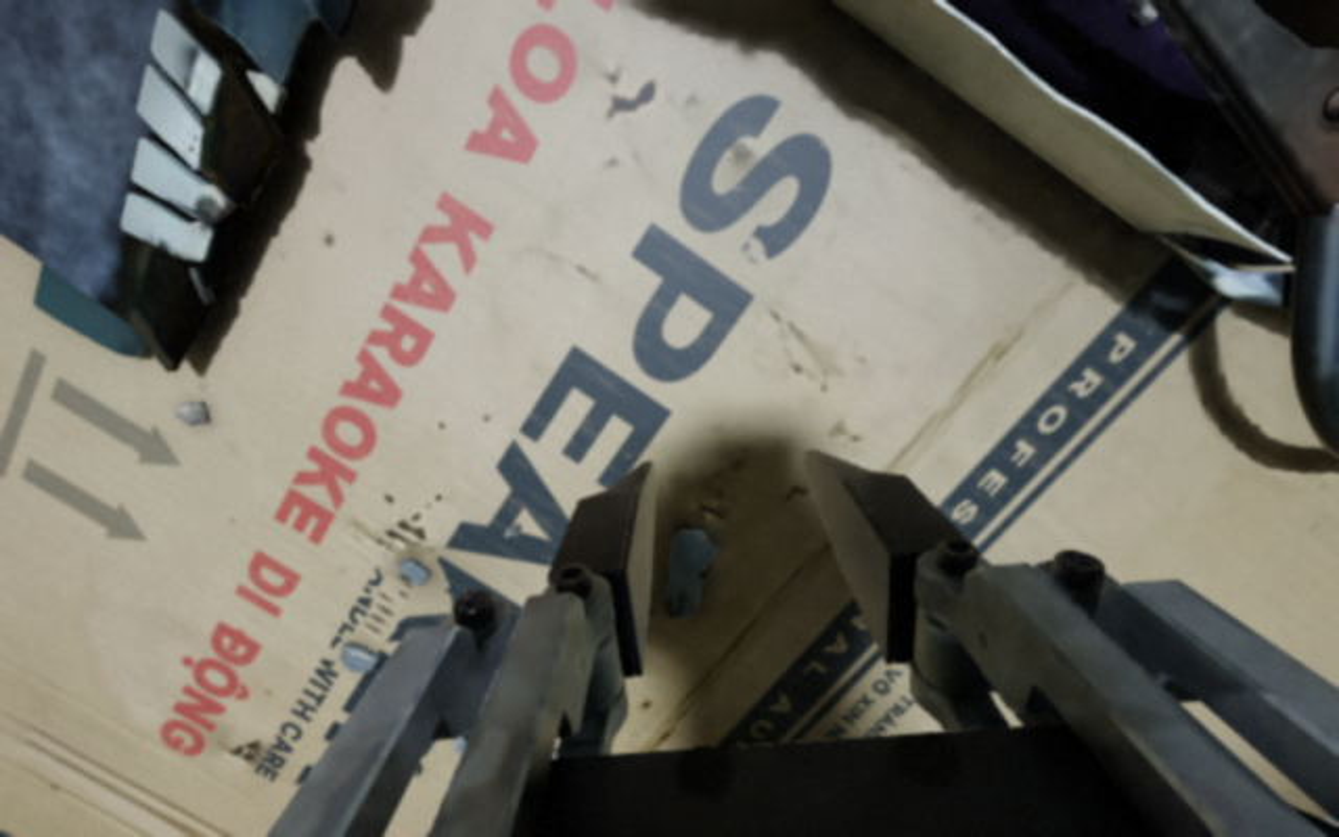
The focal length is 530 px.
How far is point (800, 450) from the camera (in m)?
0.212
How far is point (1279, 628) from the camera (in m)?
0.219
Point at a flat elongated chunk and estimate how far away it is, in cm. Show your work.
Location: (683, 578)
Edge pixels: (684, 616), (695, 525)
Size in pixels = √((695 - 684)² + (616 - 525)²) = 92 px
True size ≈ 4.0 cm
Distance = focal length · true size / size in pixels = 530 · 4.0 / 92 = 23.0 cm
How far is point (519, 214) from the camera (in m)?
0.195
